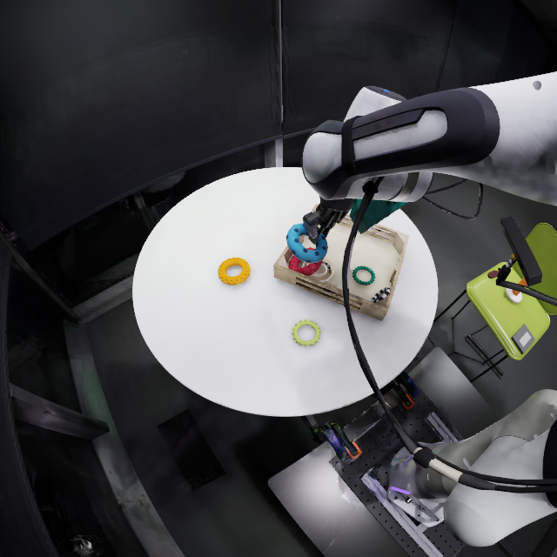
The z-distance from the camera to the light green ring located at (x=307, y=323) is 26 inches.
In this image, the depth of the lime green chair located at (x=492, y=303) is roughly 40 inches.
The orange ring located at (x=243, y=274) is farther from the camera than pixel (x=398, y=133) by 21 inches.
